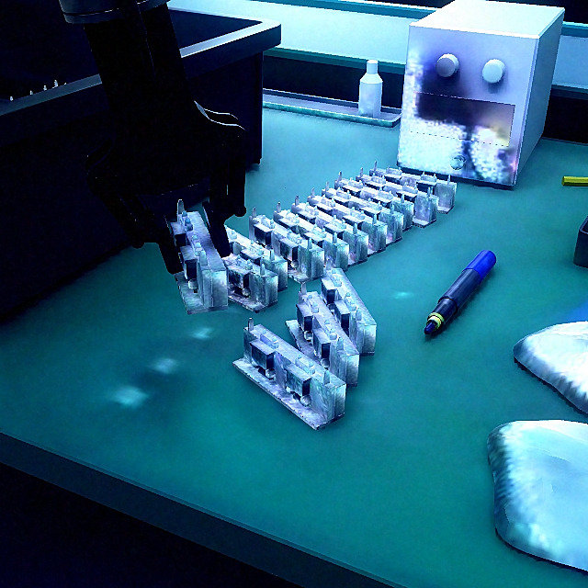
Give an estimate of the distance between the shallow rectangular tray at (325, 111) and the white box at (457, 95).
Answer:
about 0.270 metres
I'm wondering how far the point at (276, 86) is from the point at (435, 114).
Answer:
about 0.389 metres
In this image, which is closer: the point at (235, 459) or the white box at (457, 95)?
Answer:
the point at (235, 459)
